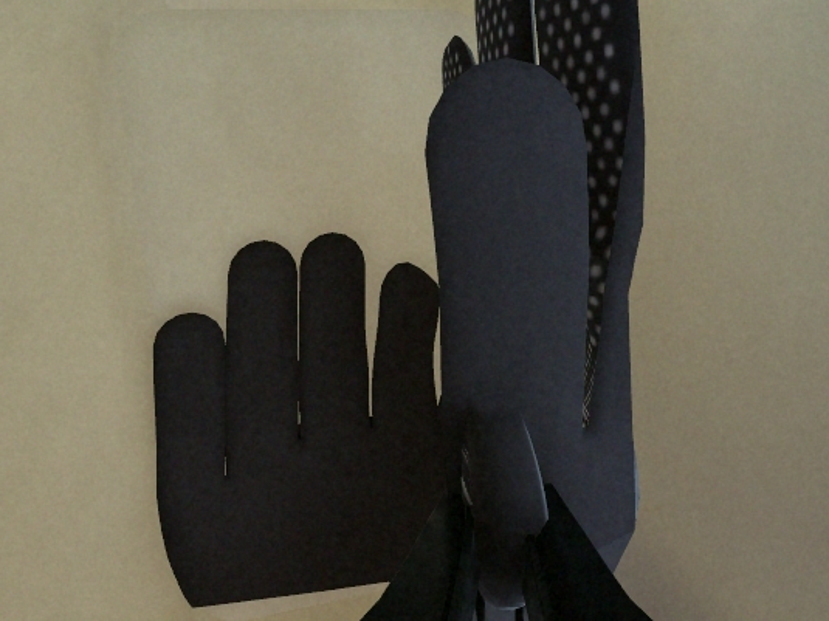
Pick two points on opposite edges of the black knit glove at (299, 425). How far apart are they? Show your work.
Real size ≈ 12.5 cm
Opposite edges: (293, 258), (305, 593)
Apparent size = √((305 − 293)² + (593 − 258)²) = 335 px
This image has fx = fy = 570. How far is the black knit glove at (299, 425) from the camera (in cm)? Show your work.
Distance from the camera = focal length × real size ÷ apparent size = 570 × 12.5 ÷ 335 = 21.3 cm
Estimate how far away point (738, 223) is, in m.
0.110
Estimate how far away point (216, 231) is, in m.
0.196
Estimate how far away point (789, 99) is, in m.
0.096
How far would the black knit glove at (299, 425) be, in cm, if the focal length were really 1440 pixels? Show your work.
Distance from the camera = focal length × real size ÷ apparent size = 1440 × 12.5 ÷ 335 = 53.7 cm
